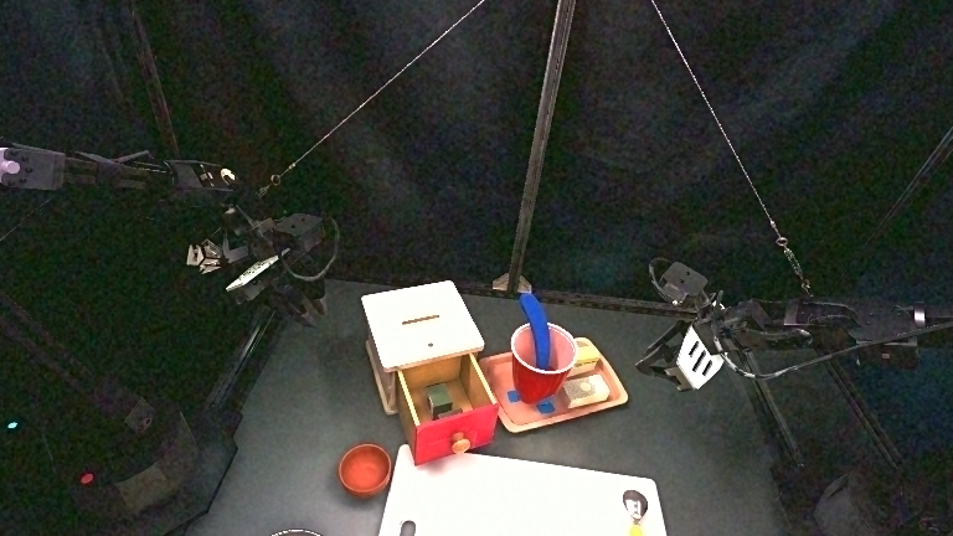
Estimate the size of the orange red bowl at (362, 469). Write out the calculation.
True size ≈ 6.9 cm
Edges: (364, 444), (364, 497)
Size in pixels = 497 - 444 = 53 px
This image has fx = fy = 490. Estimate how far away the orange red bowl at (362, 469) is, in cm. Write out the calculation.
Depth = focal length * true size / size in pixels = 490 * 6.9 / 53 = 63.8 cm
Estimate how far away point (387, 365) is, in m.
0.673
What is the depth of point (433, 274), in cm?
98.1
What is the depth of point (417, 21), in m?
0.689
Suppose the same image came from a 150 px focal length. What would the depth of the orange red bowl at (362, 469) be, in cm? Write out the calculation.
Depth = focal length * true size / size in pixels = 150 * 6.9 / 53 = 19.5 cm
